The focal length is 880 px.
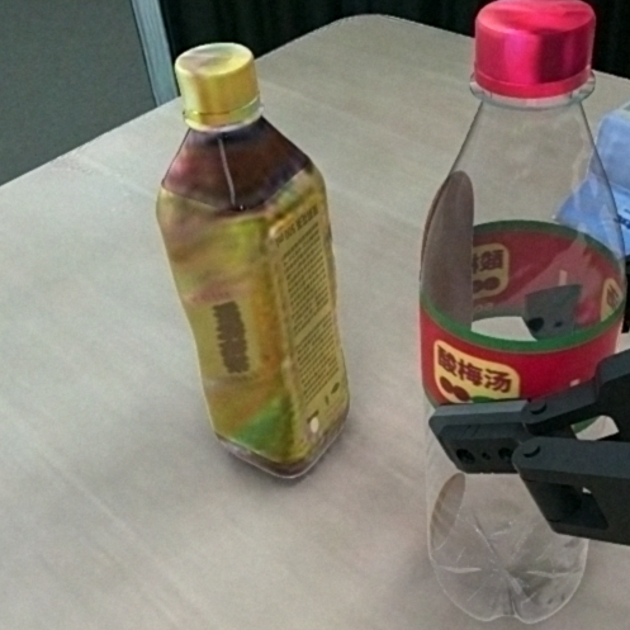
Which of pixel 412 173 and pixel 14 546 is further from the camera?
pixel 412 173

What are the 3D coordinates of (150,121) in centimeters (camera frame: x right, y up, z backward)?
(-14.4, 16.9, -76.4)

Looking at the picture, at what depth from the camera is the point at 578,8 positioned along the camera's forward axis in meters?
0.221

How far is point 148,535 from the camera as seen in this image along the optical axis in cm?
42.8

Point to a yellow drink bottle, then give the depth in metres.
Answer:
[266, 336], 0.373 metres

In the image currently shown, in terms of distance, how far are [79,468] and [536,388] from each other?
0.286 m

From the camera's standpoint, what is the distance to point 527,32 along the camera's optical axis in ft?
0.699

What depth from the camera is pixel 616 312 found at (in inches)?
10.16

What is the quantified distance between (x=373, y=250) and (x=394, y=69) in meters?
0.275

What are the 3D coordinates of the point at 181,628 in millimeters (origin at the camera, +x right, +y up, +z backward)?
(-59, -138, -388)

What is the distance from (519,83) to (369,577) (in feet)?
0.825

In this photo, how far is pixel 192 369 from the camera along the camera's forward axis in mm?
515

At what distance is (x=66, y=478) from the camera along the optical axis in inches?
18.18

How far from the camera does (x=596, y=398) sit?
0.236 meters

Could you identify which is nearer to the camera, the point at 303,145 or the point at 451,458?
the point at 451,458

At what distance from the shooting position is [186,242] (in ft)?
1.184

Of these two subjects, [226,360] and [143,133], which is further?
[143,133]

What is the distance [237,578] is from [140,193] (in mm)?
358
